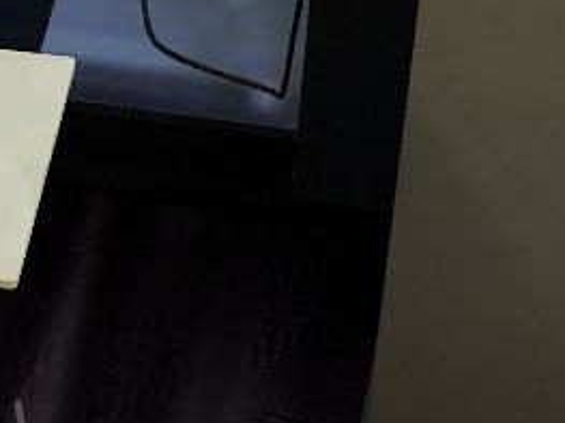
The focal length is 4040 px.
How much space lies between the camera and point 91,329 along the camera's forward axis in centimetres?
431.7

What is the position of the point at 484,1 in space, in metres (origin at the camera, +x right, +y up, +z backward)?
(0.185, 0.193, -3.727)

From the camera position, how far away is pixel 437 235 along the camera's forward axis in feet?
12.725

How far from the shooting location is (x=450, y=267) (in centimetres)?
389.8

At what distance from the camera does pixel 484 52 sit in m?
3.758

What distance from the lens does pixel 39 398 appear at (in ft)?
13.815

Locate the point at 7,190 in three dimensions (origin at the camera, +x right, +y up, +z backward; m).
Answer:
(-0.199, 0.016, -2.920)

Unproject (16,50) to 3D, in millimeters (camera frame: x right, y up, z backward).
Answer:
(-204, 123, -3092)

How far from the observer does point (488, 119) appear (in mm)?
3798

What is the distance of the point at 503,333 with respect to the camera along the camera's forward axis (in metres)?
3.933

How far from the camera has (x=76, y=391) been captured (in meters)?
4.225

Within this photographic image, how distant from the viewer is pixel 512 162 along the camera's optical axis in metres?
3.821
